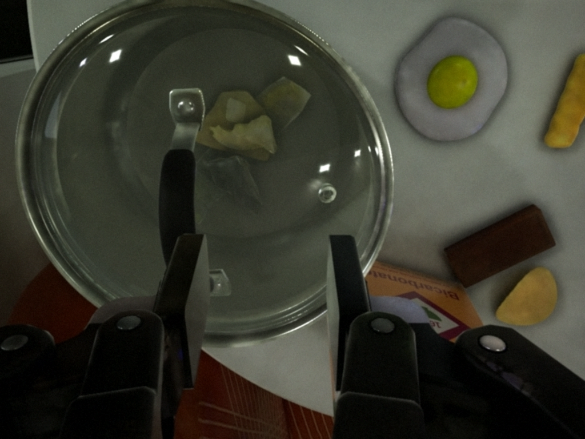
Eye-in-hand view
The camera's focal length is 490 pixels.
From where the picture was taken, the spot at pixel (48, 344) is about 3.4 inches away.
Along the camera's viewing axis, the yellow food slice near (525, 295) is 13.8 inches out.
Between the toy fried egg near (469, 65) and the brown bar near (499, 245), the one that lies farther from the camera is the brown bar.
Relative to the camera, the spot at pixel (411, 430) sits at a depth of 2.5 inches.
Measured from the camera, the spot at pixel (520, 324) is 14.4 inches away.
